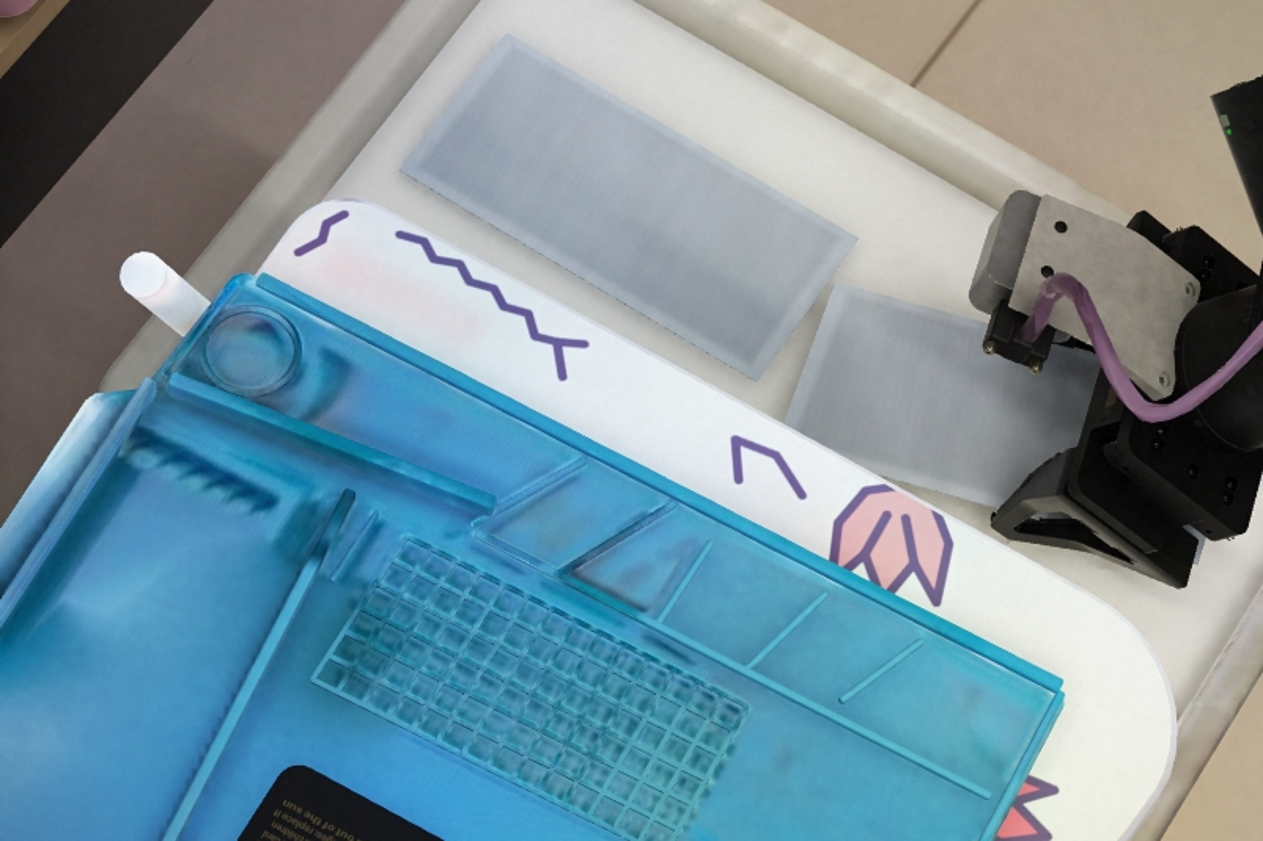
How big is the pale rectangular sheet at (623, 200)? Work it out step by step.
Actual size ~ 16.6 cm
Endpoints: (453, 99), (808, 310)
Apparent size = sqrt((808 - 453)**2 + (310 - 99)**2) = 413 px
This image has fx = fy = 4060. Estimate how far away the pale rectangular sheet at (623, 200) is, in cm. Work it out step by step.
Distance = focal length * actual size / apparent size = 4060 * 16.6 / 413 = 163.2 cm
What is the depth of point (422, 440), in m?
1.276
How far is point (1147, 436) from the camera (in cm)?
145.6
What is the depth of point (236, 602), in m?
1.244
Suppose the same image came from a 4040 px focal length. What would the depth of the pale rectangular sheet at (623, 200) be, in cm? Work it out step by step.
Distance = focal length * actual size / apparent size = 4040 * 16.6 / 413 = 162.4 cm
